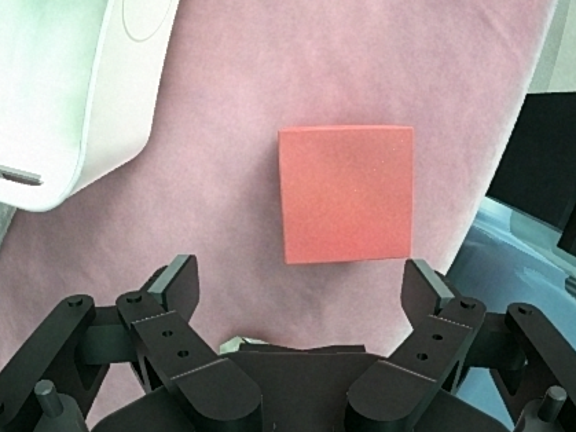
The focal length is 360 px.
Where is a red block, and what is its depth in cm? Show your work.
Position in the image: (353, 174)
Edges: (345, 125), (350, 261)
Span in the image = sqrt((350 - 345)^2 + (261 - 125)^2) = 136 px
Physical span ≈ 7.4 cm
Distance from the camera = focal length * physical span / span in the image = 360 * 7.4 / 136 = 19.6 cm
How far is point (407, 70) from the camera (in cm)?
23.6
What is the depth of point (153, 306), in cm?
9.4
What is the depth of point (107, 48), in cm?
13.2
